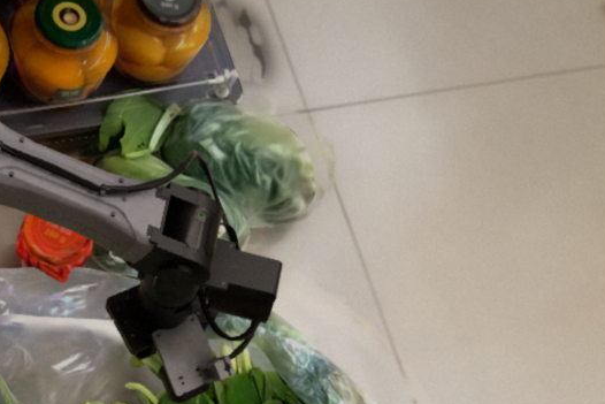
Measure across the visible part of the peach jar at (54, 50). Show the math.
Actual span ≈ 13.2 cm
Endpoints: (17, 69), (110, 22)
Span in pixels = √((110 − 17)² + (69 − 22)²) = 104 px
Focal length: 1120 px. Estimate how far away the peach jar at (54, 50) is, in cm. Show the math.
Depth = focal length × actual span / span in pixels = 1120 × 13.2 / 104 = 142.2 cm
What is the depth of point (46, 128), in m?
1.467
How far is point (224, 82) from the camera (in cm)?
156.9
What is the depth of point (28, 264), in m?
1.395
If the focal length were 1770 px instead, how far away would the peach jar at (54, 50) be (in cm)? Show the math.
Depth = focal length × actual span / span in pixels = 1770 × 13.2 / 104 = 224.7 cm
